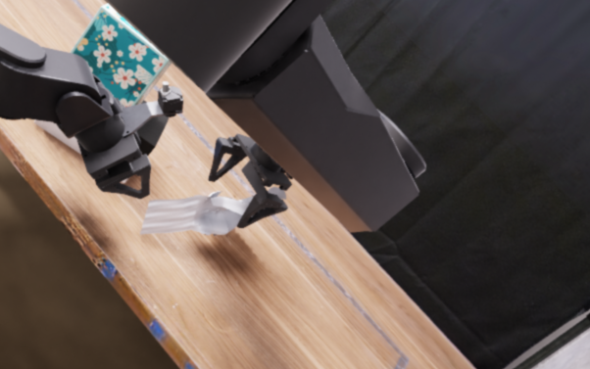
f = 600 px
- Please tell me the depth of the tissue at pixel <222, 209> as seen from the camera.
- 952 millimeters
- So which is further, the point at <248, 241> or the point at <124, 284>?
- the point at <248, 241>
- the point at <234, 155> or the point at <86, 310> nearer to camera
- the point at <234, 155>
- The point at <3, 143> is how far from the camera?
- 821 millimeters
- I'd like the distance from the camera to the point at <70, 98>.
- 623 millimeters
